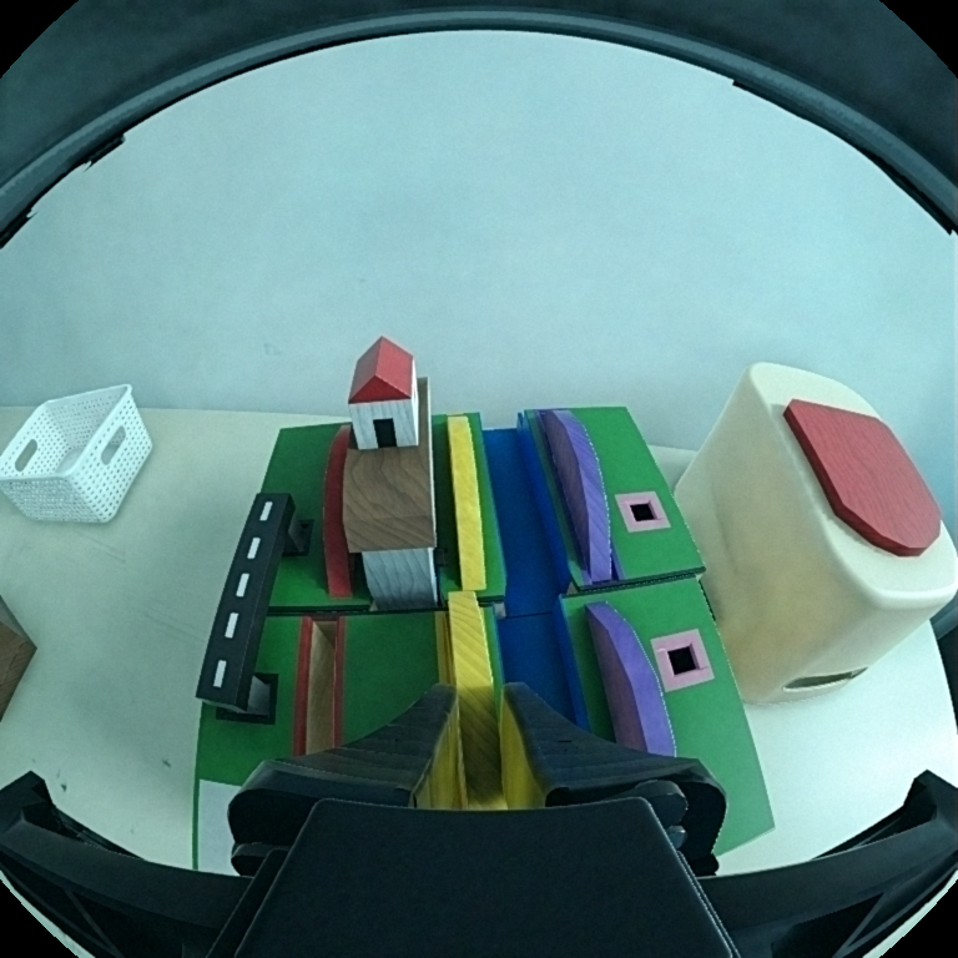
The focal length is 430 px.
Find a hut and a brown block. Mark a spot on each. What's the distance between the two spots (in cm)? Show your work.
Hut: pixel (383, 372), depth: about 14.9 cm
Brown block: pixel (376, 475), depth: about 16.0 cm
Gap in the image plane: about 3.7 cm
Depth gap = 16.0 - 14.9 = 1.1 cm
Straight-line distance = sqrt(gap in the image plane^2 + depth gap^2) = sqrt(3.7^2 + 1.1^2) = 3.9 cm
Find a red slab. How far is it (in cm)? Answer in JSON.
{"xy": [882, 502], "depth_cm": 17.9}
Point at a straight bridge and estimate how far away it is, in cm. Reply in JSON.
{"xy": [230, 672], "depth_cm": 12.5}
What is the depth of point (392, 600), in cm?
17.4
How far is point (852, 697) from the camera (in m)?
0.23
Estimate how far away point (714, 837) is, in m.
0.04
